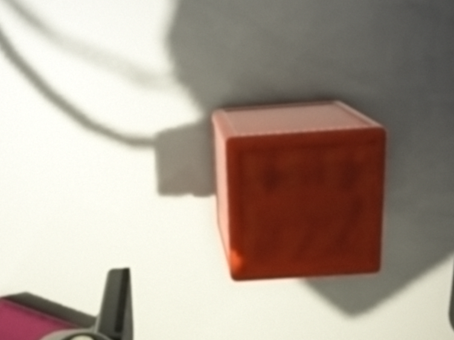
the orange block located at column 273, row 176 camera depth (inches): 8
